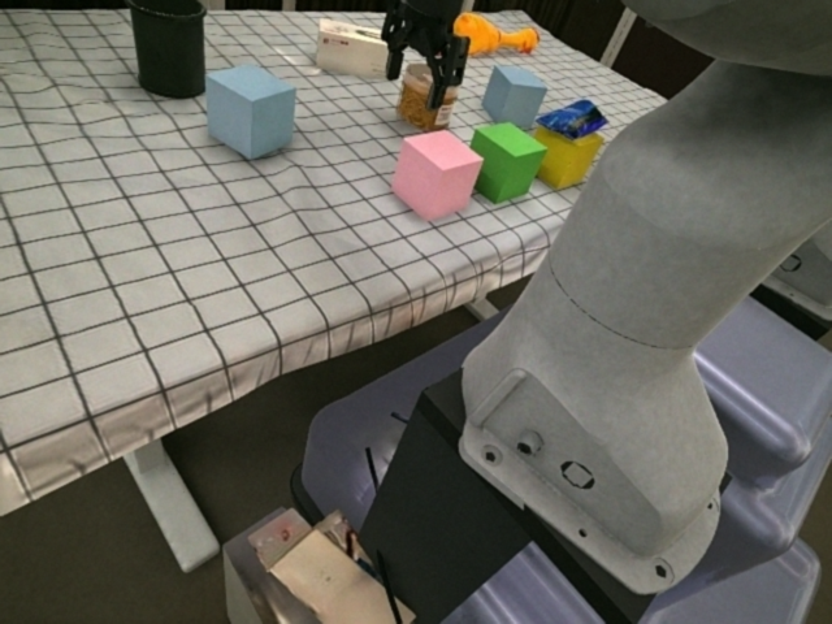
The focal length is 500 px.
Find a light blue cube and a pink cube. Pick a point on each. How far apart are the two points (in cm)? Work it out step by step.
Light blue cube: at (243, 94), depth ~ 54.3 cm
Pink cube: at (434, 169), depth ~ 54.9 cm
Difference across the image ~ 22.3 cm
Depth difference = 54.9 - 54.3 = 0.6 cm
Straight-line distance = sqrt(difference across the image**2 + depth difference**2) = sqrt(22.3**2 + 0.6**2) = 22.3 cm
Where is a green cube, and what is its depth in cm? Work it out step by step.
Pixel: (503, 157)
Edges: (485, 196), (517, 127)
Size in pixels = sqrt((517 - 485)**2 + (196 - 127)**2) = 76 px
True size ~ 10.3 cm
Depth = focal length * true size / size in pixels = 500 * 10.3 / 76 = 67.8 cm
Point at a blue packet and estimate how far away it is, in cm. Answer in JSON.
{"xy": [564, 118], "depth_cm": 67.4}
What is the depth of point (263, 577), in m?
0.631
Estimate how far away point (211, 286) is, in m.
0.439
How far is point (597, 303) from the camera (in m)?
0.282
